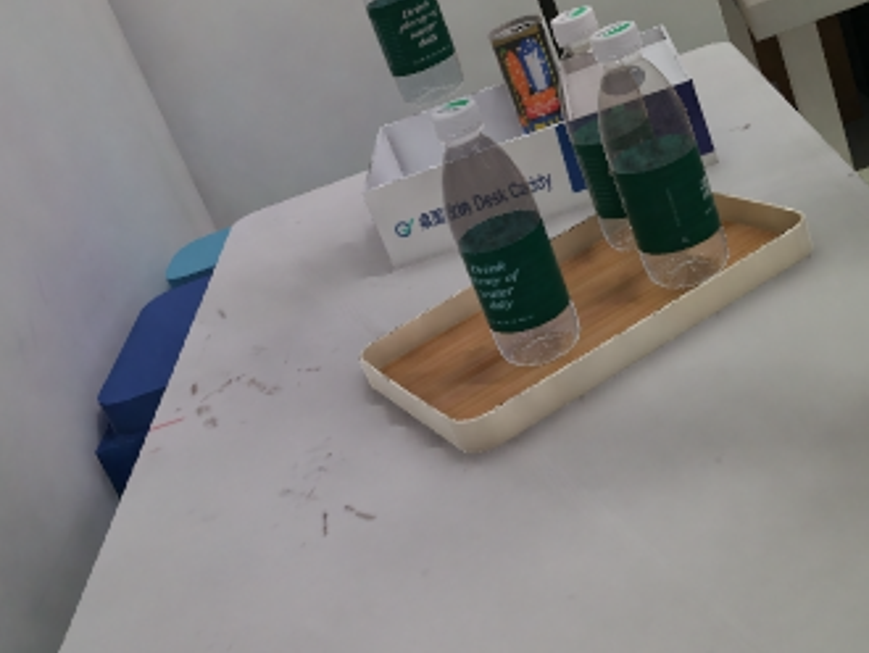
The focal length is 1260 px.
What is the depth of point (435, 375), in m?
0.920
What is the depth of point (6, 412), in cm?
112.6
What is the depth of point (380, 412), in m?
0.914
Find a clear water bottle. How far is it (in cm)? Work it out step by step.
Position in the image: (633, 98)
Opposite edges: (616, 183), (700, 155)
Apparent size = sqrt((700 - 616)^2 + (183 - 155)^2) = 89 px
Actual size ≈ 5.9 cm
Distance = focal length * actual size / apparent size = 1260 * 5.9 / 89 = 83.5 cm
